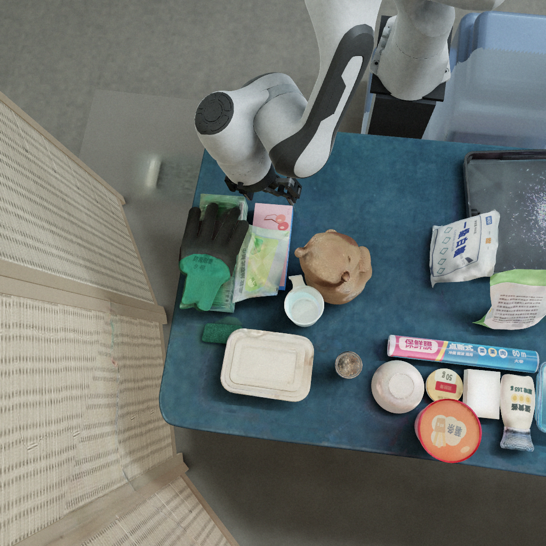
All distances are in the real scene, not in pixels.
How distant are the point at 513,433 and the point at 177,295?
2.442 feet

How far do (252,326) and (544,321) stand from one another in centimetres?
61.6

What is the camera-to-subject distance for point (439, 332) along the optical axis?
1200 millimetres

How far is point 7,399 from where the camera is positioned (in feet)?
2.896

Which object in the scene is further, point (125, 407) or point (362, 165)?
point (125, 407)

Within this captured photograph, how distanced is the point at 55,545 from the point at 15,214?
0.593m

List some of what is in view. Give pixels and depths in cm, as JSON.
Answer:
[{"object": "brown capybara plush", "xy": [340, 283], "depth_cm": 107.3}, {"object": "plastic wrap roll box", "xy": [468, 357], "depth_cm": 114.1}]

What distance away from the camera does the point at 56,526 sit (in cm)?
98.8

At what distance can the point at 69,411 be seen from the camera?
1.106m

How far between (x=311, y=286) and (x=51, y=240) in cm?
55.6

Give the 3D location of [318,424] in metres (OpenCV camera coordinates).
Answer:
(0.095, 0.315, 1.174)

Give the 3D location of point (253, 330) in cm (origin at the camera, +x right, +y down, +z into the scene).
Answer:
(-4.1, 11.8, 116.9)

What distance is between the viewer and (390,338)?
3.814 ft

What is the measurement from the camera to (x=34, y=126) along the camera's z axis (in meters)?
1.399

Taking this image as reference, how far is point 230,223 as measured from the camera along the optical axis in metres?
1.193

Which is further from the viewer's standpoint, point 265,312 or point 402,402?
point 265,312

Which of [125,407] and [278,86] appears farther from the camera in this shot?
[125,407]

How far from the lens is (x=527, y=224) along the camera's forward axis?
1234 mm
